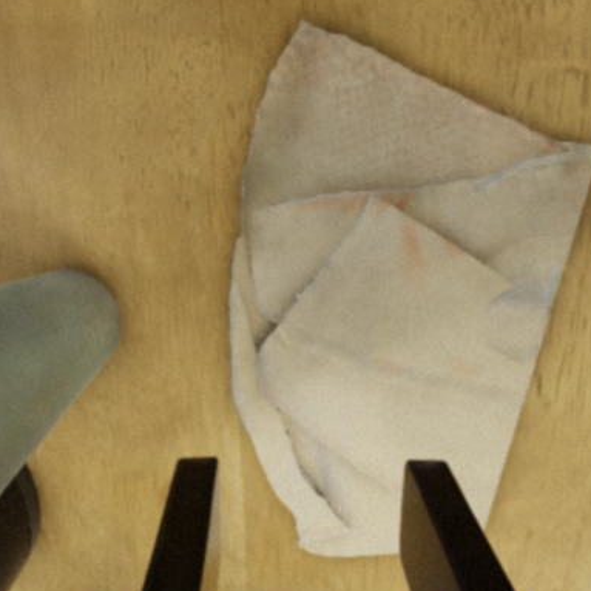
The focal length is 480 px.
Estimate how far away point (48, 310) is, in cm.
20.5
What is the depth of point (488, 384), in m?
0.213
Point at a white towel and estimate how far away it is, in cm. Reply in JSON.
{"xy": [377, 269], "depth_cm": 20.7}
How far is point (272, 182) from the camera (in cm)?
21.7
